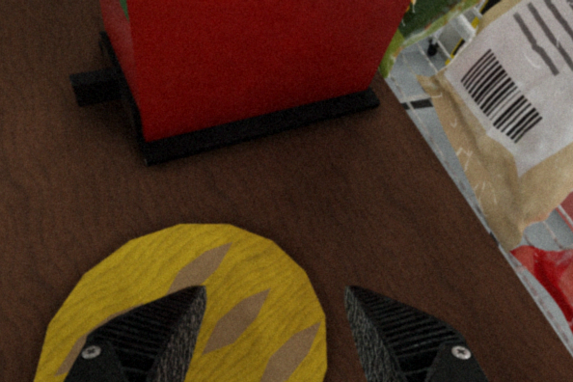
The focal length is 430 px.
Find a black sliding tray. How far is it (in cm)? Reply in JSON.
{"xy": [107, 81], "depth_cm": 25.3}
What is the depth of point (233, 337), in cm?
22.1
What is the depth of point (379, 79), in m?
0.334
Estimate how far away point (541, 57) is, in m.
0.253
